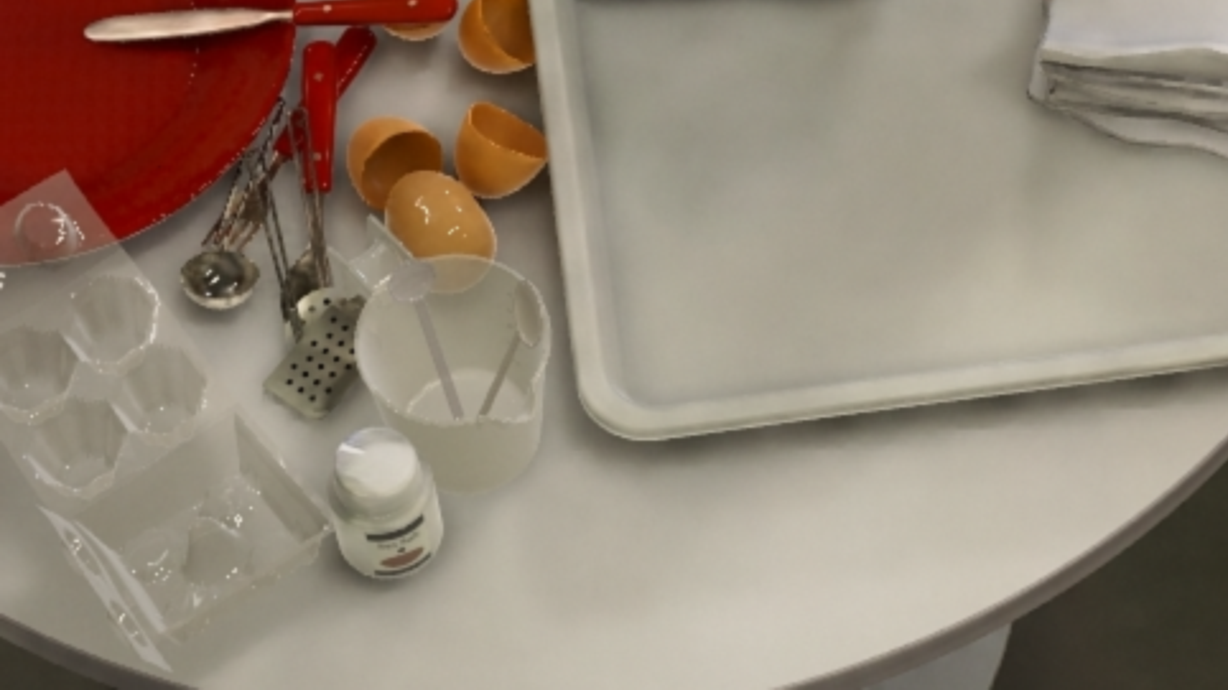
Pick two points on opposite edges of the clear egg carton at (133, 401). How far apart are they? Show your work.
Actual span ~ 9.3 cm
Opposite edges: (30, 483), (198, 351)
Apparent span = sqrt((198 - 30)**2 + (483 - 351)**2) = 214 px
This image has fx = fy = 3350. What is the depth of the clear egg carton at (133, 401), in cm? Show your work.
Depth = focal length * actual span / apparent span = 3350 * 9.3 / 214 = 145.6 cm
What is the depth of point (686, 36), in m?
1.621
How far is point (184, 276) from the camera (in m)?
1.531
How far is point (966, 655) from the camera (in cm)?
222.4
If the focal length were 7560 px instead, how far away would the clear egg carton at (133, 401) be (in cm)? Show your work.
Depth = focal length * actual span / apparent span = 7560 * 9.3 / 214 = 328.5 cm
